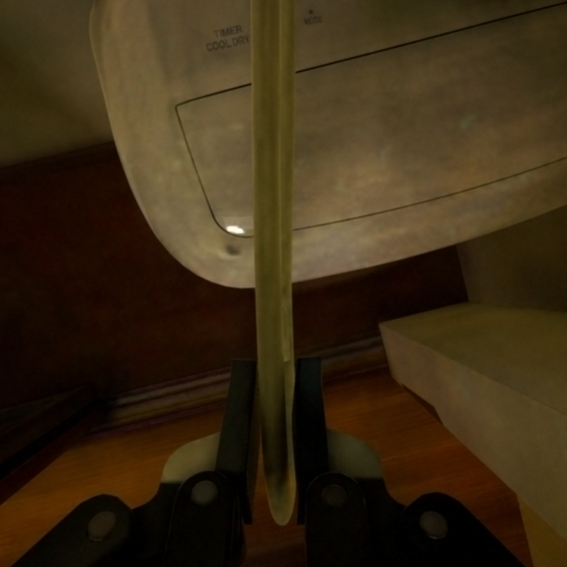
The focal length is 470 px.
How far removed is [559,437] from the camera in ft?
1.116

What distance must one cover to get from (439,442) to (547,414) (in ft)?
2.350

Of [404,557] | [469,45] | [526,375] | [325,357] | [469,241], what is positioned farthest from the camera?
[325,357]

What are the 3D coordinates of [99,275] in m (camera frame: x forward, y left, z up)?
(1.019, 0.392, 0.018)

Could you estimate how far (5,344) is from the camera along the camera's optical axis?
1.021m

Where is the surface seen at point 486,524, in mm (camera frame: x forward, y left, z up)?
(1007, -437, -520)

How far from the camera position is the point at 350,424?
1011 mm

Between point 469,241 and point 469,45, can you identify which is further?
point 469,241

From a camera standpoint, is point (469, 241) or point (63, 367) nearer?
point (469, 241)

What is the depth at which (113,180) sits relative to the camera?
101.9 centimetres

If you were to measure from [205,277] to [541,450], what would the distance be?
0.311 meters

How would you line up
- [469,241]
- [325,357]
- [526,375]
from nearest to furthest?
1. [526,375]
2. [469,241]
3. [325,357]

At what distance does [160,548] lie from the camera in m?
0.090

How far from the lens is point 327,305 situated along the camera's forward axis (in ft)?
3.321

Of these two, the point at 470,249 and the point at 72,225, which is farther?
the point at 72,225

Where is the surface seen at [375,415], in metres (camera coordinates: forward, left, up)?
(1.011, -0.197, -0.285)

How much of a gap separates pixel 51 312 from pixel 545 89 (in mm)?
990

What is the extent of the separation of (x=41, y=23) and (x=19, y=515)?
0.968 m

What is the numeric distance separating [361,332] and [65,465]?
0.694m

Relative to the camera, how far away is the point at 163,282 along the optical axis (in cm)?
101.7

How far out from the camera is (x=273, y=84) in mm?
109

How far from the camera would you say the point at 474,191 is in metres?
0.350

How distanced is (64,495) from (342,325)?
2.282 feet
